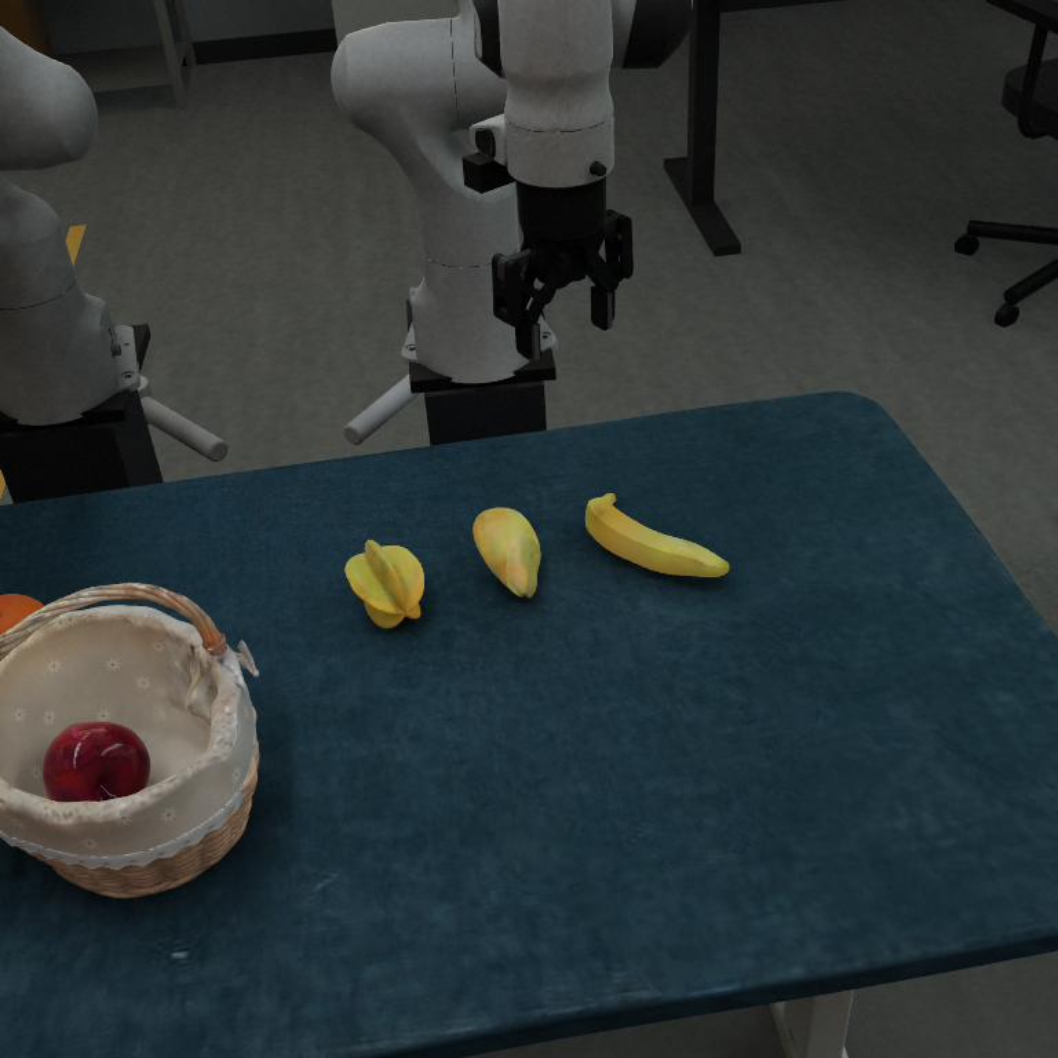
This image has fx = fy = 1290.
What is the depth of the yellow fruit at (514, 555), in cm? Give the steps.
Real size ≈ 8.6 cm
Endpoints: (486, 509), (535, 588)
Size in pixels = sqrt((535 - 486)^2 + (588 - 509)^2) = 93 px
Distance = focal length * real size / size in pixels = 1290 * 8.6 / 93 = 119.3 cm
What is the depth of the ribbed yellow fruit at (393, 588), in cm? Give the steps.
Real size ≈ 8.5 cm
Endpoints: (365, 542), (412, 618)
Size in pixels = sqrt((412 - 365)^2 + (618 - 542)^2) = 89 px
Distance = focal length * real size / size in pixels = 1290 * 8.5 / 89 = 123.2 cm
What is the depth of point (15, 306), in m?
1.397
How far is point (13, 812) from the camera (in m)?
0.878
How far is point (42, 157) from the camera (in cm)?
130.3
